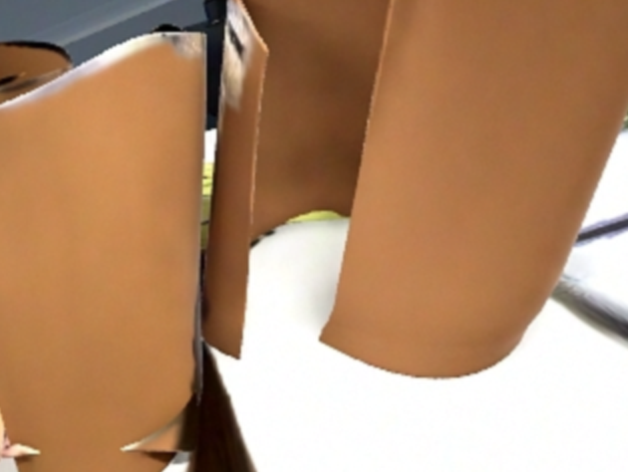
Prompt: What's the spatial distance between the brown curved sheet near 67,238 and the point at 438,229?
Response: The vector from the brown curved sheet near 67,238 to the point at 438,229 has a length of 293mm.

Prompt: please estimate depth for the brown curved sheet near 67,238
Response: The brown curved sheet near 67,238 sits 346mm from the camera.

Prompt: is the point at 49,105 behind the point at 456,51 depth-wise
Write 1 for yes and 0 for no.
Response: 0

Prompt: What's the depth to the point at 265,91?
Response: From the viewpoint of this photo, the point at 265,91 is 550mm away.

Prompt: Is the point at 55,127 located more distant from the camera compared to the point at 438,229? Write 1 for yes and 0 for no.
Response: 0

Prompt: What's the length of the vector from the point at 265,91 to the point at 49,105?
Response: Measured in 3D, the distance from the point at 265,91 to the point at 49,105 is 275mm.

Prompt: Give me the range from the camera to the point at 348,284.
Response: Seen from the camera, the point at 348,284 lies at a depth of 491mm.

